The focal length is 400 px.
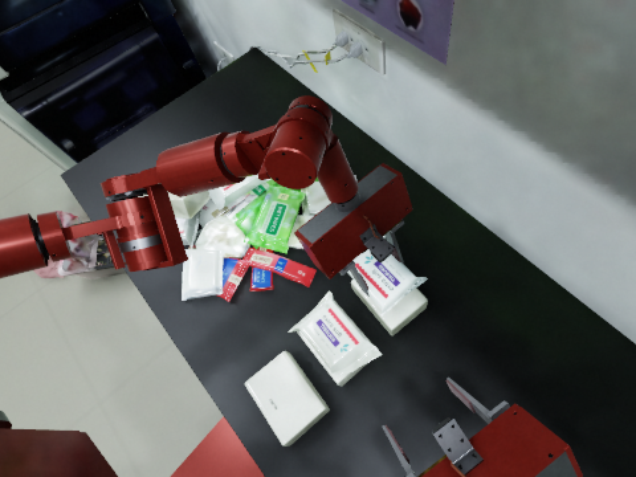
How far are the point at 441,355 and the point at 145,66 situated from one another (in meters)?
1.280

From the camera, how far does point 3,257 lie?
47.8cm

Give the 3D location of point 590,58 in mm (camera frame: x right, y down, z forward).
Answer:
(285, -188, 397)

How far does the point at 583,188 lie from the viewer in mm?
516

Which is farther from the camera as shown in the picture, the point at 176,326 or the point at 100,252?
the point at 100,252

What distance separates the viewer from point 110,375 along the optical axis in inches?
62.60

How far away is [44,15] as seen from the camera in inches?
45.28

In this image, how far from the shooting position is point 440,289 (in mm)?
745

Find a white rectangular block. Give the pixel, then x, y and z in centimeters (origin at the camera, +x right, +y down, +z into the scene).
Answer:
(285, 408), at (-5.0, 27.4, 65.7)

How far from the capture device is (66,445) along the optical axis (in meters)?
0.458

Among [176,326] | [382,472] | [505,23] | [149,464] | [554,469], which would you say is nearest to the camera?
[554,469]

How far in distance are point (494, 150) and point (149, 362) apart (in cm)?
145.9

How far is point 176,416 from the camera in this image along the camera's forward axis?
1.475 metres

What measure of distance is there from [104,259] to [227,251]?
118.7cm

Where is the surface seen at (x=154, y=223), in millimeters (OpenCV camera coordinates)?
(-210, -20, 549)

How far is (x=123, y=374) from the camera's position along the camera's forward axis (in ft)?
5.192

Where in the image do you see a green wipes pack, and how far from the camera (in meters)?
(253,207), 0.885 meters

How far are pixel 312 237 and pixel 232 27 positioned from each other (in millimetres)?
928

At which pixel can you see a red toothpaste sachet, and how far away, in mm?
(288,270), 810 mm

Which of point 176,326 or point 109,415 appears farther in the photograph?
point 109,415
